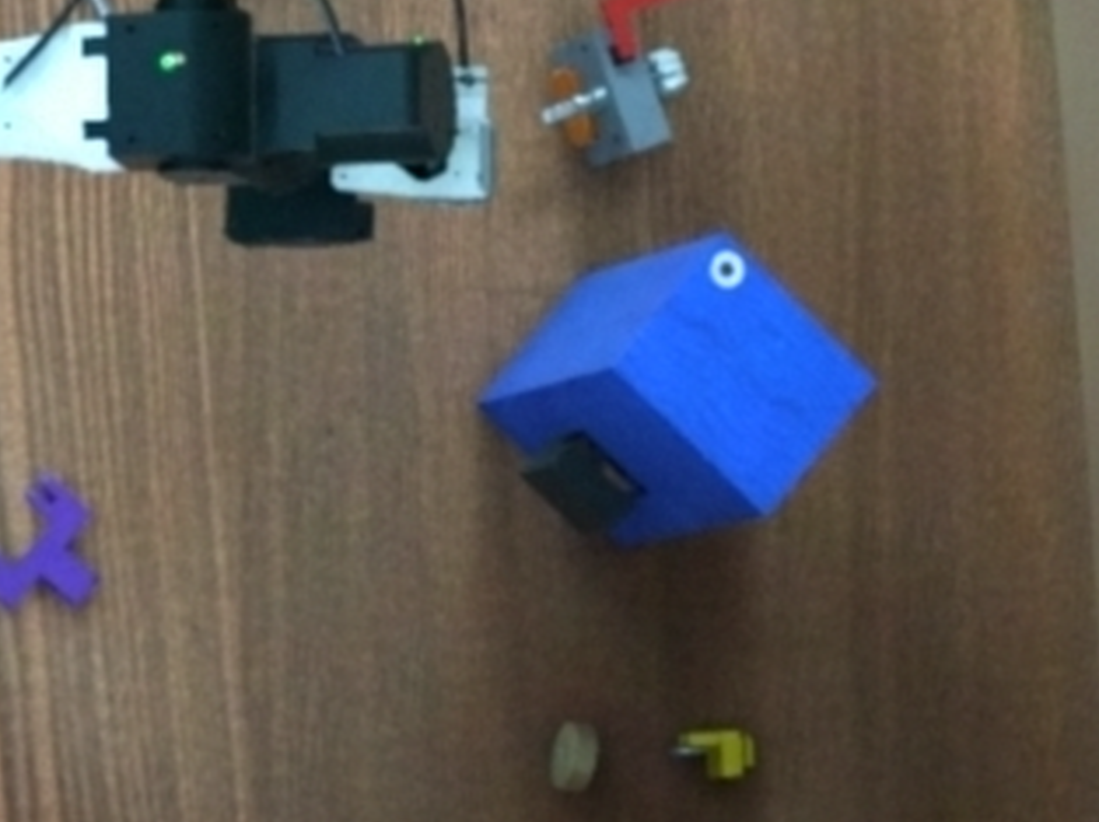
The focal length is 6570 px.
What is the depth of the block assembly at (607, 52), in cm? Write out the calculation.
Real size ≈ 6.6 cm
Edge pixels: (566, 42), (682, 72)
Apparent size = √((682 − 566)² + (72 − 42)²) = 120 px
Depth = focal length × real size / apparent size = 6570 × 6.6 / 120 = 361.4 cm
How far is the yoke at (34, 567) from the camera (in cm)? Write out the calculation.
Real size ≈ 7.0 cm
Edge pixels: (3, 604), (87, 507)
Apparent size = √((87 − 3)² + (604 − 507)²) = 128 px
Depth = focal length × real size / apparent size = 6570 × 7.0 / 128 = 359.3 cm
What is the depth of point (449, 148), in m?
3.077
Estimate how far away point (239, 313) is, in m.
3.589
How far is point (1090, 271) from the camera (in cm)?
375.0
